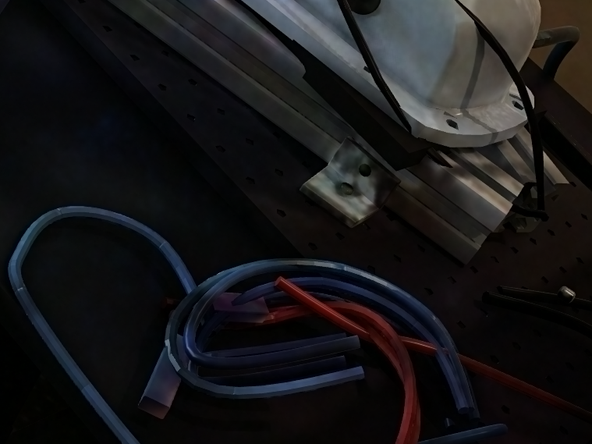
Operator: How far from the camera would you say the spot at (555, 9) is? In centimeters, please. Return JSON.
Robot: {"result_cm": 183.6}
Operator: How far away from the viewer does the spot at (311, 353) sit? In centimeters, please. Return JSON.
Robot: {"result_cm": 53.6}
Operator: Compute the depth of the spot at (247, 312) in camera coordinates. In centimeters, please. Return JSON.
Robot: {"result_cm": 58.8}
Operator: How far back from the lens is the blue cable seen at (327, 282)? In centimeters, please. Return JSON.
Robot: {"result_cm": 61.7}
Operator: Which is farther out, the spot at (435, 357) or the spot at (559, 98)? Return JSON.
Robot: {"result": "spot at (559, 98)"}
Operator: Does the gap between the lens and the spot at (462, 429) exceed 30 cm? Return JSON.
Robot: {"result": true}
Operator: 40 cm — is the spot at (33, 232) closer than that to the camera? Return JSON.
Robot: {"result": false}
